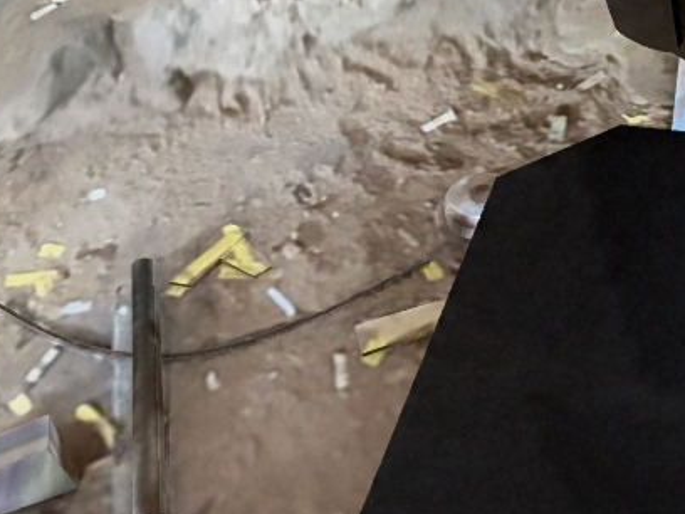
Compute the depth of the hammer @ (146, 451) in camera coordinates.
The hammer @ (146, 451) appears at a camera distance of 629 mm.
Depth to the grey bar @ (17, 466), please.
Judging by eye, the grey bar @ (17, 466) is 602 mm from the camera.
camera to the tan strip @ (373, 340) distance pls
The tan strip @ (373, 340) sits 693 mm from the camera.
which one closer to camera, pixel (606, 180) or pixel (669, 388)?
In this photo, of pixel (606, 180) and pixel (669, 388), the one closer to the camera is pixel (669, 388).
